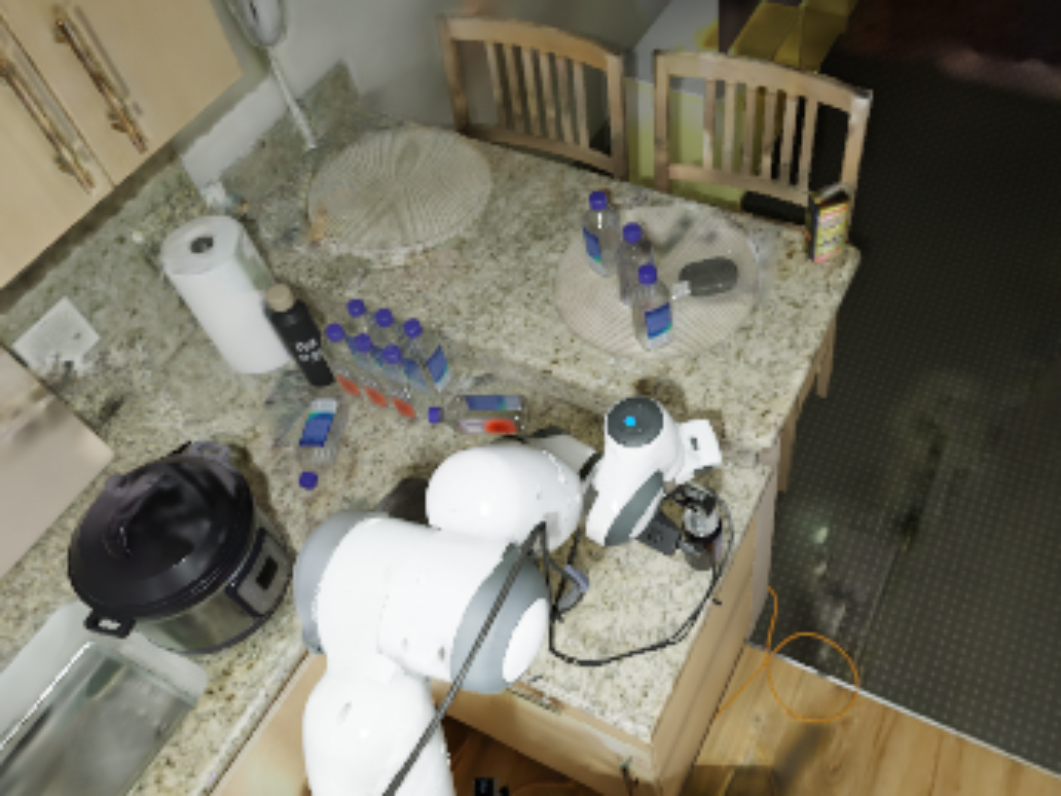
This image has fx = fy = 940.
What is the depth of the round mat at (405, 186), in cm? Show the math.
Physical size ≈ 36.7 cm
Edge pixels: (312, 186), (484, 186)
Size in pixels = 484 - 312 = 172 px
Distance from the camera = focal length · physical size / size in pixels = 940 · 36.7 / 172 = 200.6 cm
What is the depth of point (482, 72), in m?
2.587
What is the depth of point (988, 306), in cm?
289.6
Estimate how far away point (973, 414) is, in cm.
266.2
